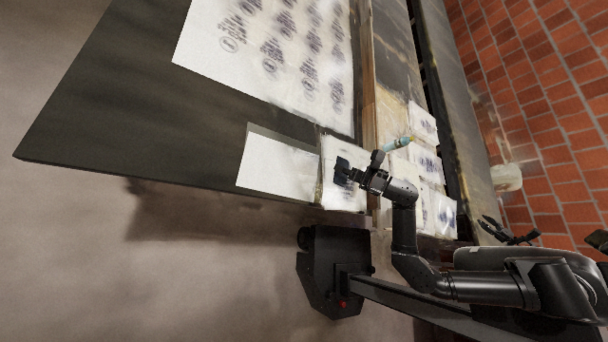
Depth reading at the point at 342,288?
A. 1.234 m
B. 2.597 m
A
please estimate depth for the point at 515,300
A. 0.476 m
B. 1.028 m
A
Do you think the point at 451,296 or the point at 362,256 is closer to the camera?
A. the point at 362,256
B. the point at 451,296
B
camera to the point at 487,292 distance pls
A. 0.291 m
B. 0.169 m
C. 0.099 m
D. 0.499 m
D
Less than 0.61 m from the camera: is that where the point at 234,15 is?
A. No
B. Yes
A
